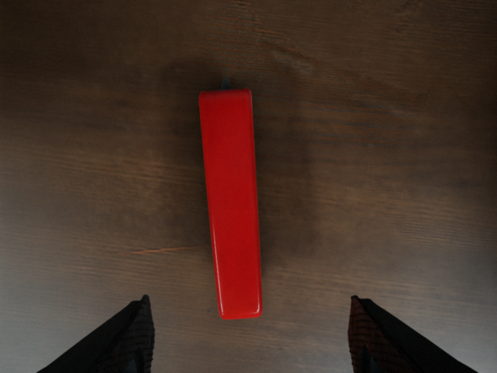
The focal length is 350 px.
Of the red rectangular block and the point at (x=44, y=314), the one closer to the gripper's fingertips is the red rectangular block.
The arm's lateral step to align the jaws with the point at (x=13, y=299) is 5 inches left.
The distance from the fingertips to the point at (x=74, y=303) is 5 inches.
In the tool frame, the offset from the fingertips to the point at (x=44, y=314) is 4 inches left, 3 inches down and 3 inches forward.
